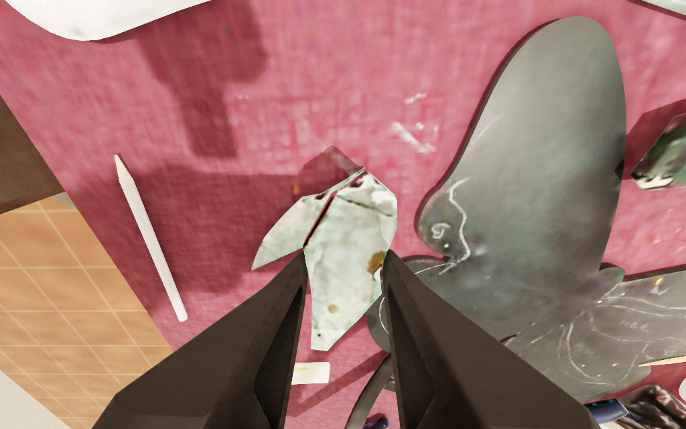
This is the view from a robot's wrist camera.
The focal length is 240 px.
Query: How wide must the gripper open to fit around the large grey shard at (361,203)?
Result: That'd be about 3.6 cm.
